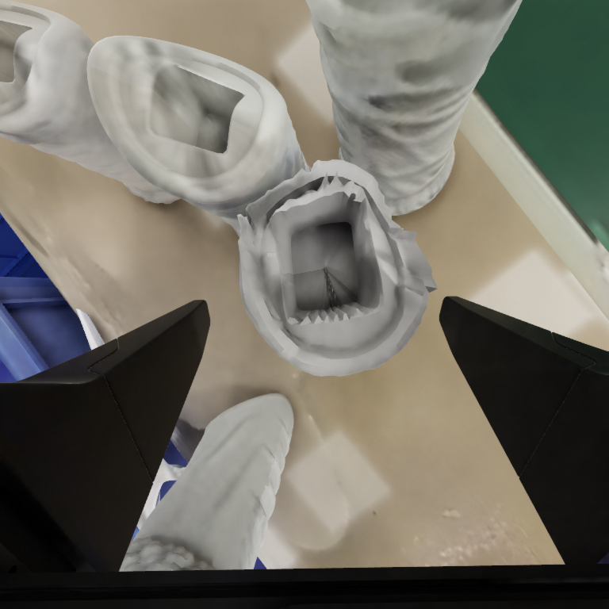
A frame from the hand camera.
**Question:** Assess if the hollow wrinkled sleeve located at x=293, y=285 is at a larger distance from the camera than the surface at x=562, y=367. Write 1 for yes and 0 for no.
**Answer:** 1

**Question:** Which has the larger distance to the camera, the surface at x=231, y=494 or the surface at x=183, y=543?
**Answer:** surface at x=231, y=494

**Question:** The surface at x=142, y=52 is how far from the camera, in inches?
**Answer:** 3.6

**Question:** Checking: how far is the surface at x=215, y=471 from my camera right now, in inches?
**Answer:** 5.9

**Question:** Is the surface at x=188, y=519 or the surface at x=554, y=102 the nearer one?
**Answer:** surface at x=188, y=519

